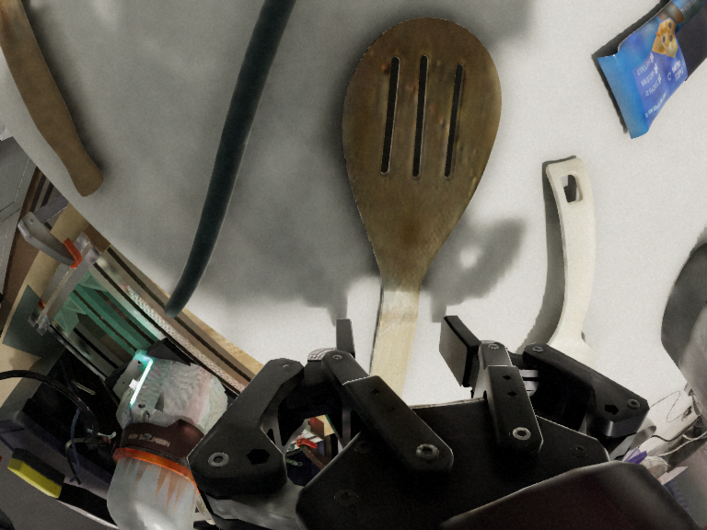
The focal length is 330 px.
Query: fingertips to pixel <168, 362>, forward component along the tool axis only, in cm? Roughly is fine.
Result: Along the gripper's pointing direction, pixel <168, 362> lies ahead of the fingertips by 21 cm.
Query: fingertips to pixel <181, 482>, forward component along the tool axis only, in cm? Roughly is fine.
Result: Along the gripper's pointing direction, pixel <181, 482> lies ahead of the fingertips by 7 cm.
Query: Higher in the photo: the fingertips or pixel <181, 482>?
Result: In the photo, the fingertips appear higher than pixel <181, 482>.
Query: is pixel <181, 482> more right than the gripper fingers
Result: No.
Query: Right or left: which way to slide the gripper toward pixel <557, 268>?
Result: Relative to the end effector, pixel <557, 268> falls on the right.
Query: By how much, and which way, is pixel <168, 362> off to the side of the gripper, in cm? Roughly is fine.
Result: The lateral shift required before the jaws line up with pixel <168, 362> is 27 cm to the left.
